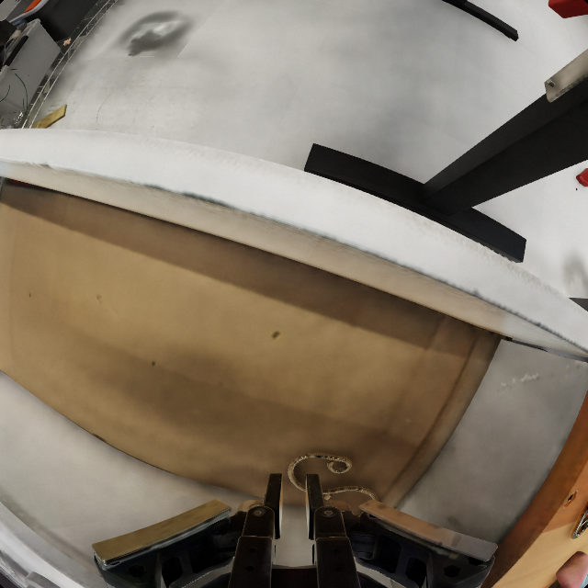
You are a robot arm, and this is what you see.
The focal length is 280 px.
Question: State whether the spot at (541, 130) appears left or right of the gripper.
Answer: right

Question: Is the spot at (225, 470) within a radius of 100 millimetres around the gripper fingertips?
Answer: yes

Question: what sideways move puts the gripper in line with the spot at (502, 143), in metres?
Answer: 0.281 metres right

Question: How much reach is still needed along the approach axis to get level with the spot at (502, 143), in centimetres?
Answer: 9.5 centimetres

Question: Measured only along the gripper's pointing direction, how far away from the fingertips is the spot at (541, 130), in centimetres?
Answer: 2.0 centimetres

